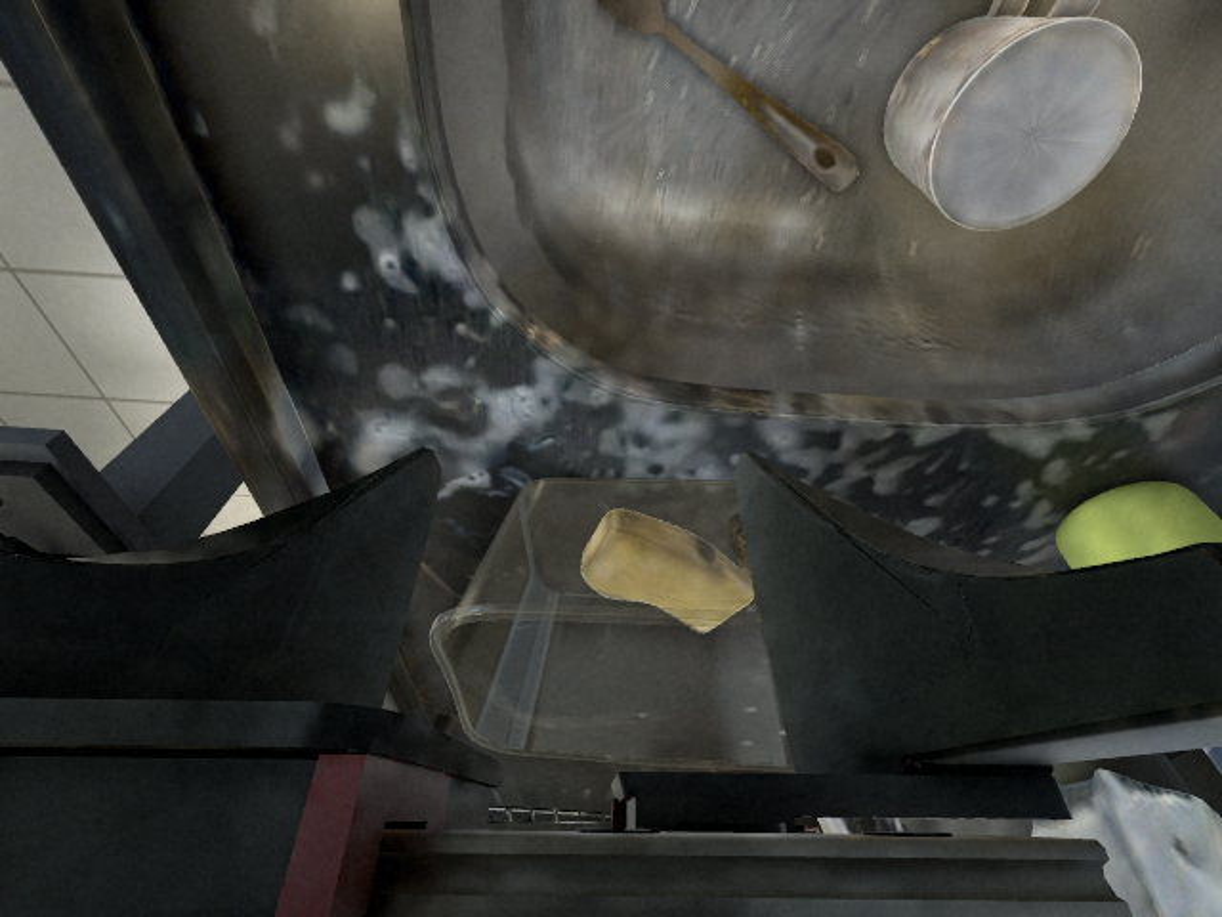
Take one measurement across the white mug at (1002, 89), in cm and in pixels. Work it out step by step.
Real size: about 10.2 cm
Edges: (950, 27), (1084, 187)
Size in pixels = sqrt((1084 - 950)^2 + (187 - 27)^2) = 209 px
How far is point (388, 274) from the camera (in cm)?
19.6
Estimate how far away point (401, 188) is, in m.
0.18
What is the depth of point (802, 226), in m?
0.35
